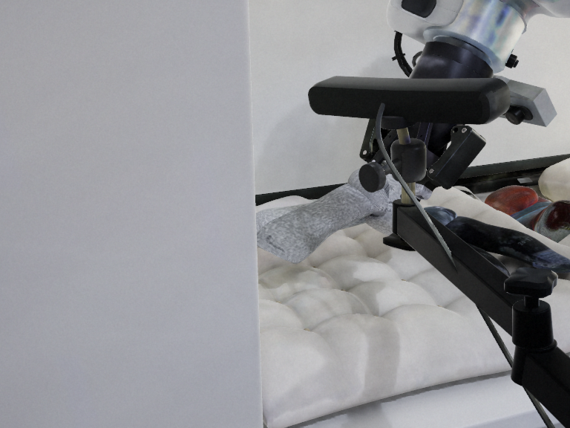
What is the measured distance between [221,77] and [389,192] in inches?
11.97

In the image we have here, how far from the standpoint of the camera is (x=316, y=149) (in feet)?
3.374

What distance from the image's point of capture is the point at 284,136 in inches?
39.63

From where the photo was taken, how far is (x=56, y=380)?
0.506 metres

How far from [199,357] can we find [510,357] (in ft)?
0.680

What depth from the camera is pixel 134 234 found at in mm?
498

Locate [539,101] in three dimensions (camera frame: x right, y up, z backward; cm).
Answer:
(25.4, 11.2, -79.0)

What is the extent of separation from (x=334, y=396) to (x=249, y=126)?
24.0cm

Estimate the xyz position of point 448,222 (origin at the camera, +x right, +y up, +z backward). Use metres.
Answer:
(0.170, -0.009, -0.820)

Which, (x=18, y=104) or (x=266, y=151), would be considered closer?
(x=18, y=104)

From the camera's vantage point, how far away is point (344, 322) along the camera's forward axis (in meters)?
0.669

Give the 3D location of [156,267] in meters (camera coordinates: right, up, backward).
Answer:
(-0.083, -0.035, -0.510)

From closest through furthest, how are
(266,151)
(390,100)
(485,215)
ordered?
(390,100)
(485,215)
(266,151)

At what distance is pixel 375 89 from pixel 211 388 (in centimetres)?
27.5

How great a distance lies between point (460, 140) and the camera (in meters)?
0.730

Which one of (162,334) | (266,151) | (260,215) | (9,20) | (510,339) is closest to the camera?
(9,20)

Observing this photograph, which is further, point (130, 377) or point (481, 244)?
point (481, 244)

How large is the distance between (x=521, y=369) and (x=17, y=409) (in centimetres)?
31.8

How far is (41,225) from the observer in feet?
1.557

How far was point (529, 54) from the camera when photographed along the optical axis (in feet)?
3.632

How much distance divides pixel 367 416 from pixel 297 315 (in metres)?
0.111

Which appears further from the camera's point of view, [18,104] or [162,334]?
[162,334]

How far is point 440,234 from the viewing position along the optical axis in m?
0.608
